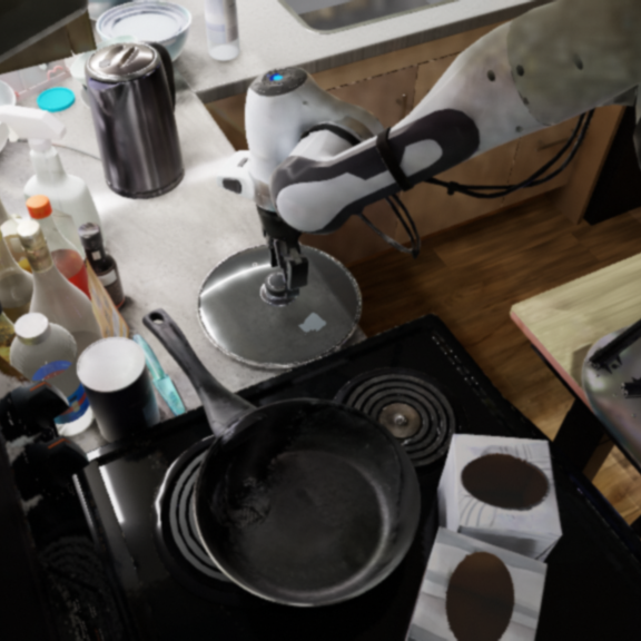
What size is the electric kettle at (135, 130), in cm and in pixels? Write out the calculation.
Actual span ≈ 25.4 cm
Edge pixels: (125, 42), (142, 192)
Apparent span = √((142 − 125)² + (192 − 42)²) = 151 px
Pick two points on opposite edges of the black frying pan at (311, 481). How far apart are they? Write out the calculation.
Actual span ≈ 22.1 cm
Edge pixels: (211, 558), (293, 398)
Apparent span = √((293 − 211)² + (558 − 398)²) = 180 px
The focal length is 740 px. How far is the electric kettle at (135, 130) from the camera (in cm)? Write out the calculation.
Depth = focal length × actual span ÷ apparent span = 740 × 25.4 ÷ 151 = 124.5 cm
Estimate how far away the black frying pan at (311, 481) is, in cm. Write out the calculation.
Depth = focal length × actual span ÷ apparent span = 740 × 22.1 ÷ 180 = 90.9 cm
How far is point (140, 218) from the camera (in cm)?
132.8
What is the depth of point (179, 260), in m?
1.260
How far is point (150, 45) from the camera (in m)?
1.271
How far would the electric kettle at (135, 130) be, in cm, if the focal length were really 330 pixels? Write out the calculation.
Depth = focal length × actual span ÷ apparent span = 330 × 25.4 ÷ 151 = 55.5 cm
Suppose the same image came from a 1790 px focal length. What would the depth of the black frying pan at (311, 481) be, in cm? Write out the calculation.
Depth = focal length × actual span ÷ apparent span = 1790 × 22.1 ÷ 180 = 219.8 cm
